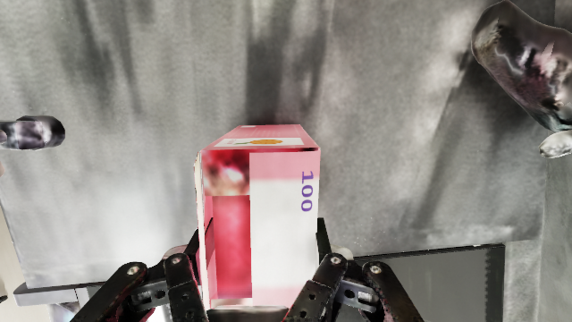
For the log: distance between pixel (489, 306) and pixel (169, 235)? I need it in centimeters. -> 40.2 cm
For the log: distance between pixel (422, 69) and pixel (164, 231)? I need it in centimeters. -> 34.7 cm
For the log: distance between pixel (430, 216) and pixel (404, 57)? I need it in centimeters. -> 18.4 cm
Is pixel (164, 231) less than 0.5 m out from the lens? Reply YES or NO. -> YES
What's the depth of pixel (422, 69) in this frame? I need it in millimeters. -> 289 mm
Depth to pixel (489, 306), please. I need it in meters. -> 0.334 m
